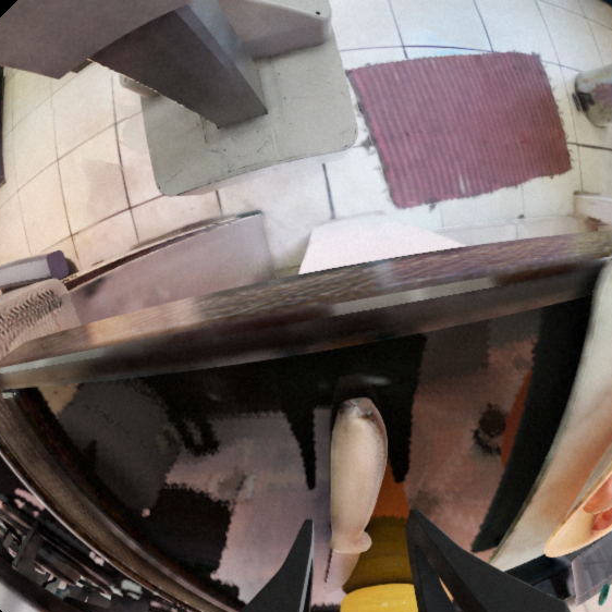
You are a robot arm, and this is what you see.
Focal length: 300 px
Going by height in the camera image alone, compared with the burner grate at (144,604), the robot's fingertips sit higher.
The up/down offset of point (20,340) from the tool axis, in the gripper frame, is 2.6 inches up.
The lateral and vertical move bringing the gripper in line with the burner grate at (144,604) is 7.8 inches left and 8.7 inches down.
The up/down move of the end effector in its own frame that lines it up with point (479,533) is 2.2 inches down.
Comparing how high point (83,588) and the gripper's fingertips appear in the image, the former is lower.
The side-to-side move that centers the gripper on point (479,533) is 3.2 inches right.
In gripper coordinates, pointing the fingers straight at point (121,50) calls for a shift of 8.7 inches left and 12.9 inches up.
